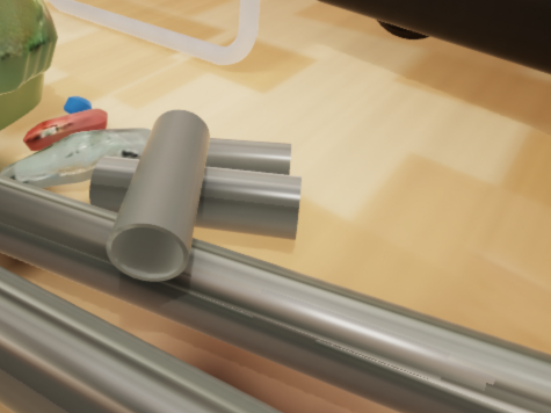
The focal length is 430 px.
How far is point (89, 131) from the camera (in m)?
0.276
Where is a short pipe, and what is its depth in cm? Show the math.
Location: (249, 200)
Opposite edges: (245, 234), (252, 171)
Apparent size = √((252 − 245)² + (234 − 171)²) = 63 px
True size ≈ 3.1 cm
Distance from the camera = focal length × true size / apparent size = 430 × 3.1 / 63 = 21.2 cm
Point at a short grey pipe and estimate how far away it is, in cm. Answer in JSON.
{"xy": [150, 209], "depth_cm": 14.7}
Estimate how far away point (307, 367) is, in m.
0.151
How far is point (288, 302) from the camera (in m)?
0.154
